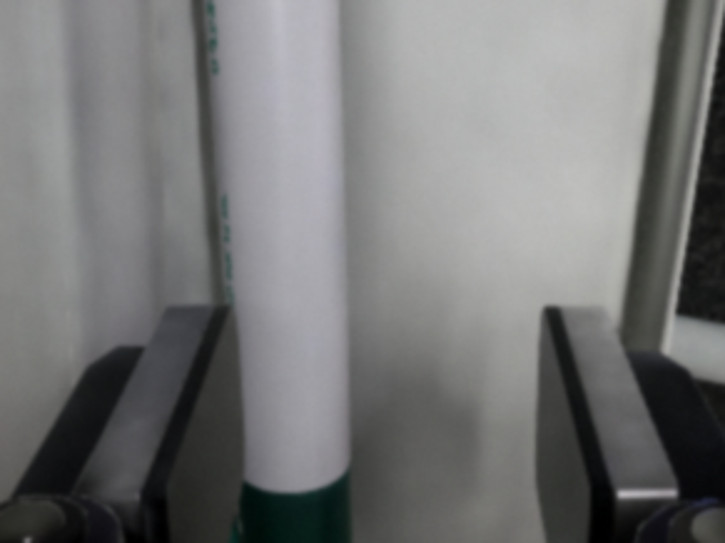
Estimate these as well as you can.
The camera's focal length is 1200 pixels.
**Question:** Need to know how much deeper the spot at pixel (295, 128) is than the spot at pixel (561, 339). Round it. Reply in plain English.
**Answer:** Around 4 centimeters, I think.

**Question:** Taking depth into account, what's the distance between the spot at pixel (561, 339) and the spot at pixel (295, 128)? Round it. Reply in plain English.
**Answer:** Roughly 6 centimeters in a straight line.

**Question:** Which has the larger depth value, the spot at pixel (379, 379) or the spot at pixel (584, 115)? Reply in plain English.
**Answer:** The spot at pixel (379, 379), it's more distant.

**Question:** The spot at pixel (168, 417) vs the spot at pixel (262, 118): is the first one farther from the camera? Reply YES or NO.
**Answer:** NO

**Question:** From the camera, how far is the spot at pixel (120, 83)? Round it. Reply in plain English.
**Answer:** The depth is 16 centimeters.

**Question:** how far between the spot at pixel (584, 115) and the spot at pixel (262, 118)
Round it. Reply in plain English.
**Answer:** ~4 centimeters

